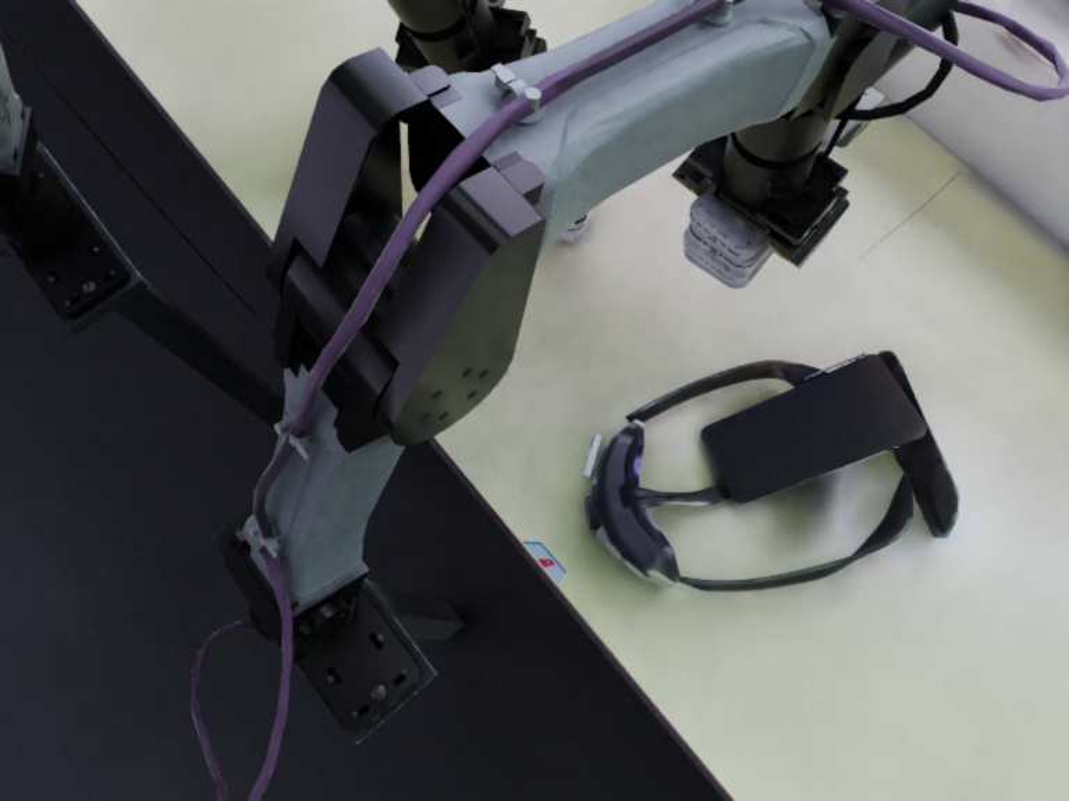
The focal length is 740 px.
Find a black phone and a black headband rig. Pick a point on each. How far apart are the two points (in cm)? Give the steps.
Black phone: pixel (788, 430), depth ≈ 62.1 cm
Black headband rig: pixel (931, 481), depth ≈ 59.7 cm
Difference in the image plane ≈ 11.5 cm
Depth difference = 62.1 - 59.7 = 2.4 cm
Straight-line distance = √(difference in the image plane² + depth difference²) = √(11.5² + 2.4²) = 11.7 cm
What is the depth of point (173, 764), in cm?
127.9
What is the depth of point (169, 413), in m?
1.478
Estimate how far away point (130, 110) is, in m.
1.713
